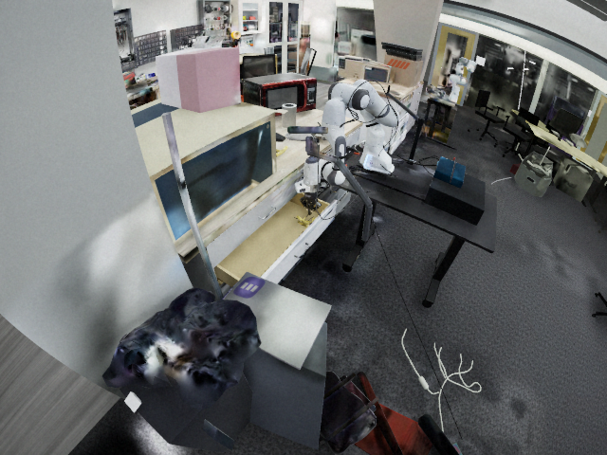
what's the real distance the surface at (45, 341) to the surface at (292, 143)
Around 158.7 centimetres
what's the real distance the cabinet drawer near (283, 192) to the pink white box near (214, 70)
Around 70.5 centimetres
what's the real distance the surface at (115, 284) to the surface at (387, 166)
Around 149.0 centimetres
what's the real distance the surface at (182, 175) to the surface at (235, 245)
Around 53.0 centimetres
how far away is the cabinet drawer near (283, 192) from the camera in this shot
Around 143.5 centimetres
Depth-wise, which is further back, the surface at (387, 166) or the pink white box near (214, 70)?
The surface at (387, 166)
Could you estimate how far the surface at (115, 284) is from the camera?
Around 73.3 centimetres
distance from camera to the surface at (235, 245)?
Around 124.9 centimetres
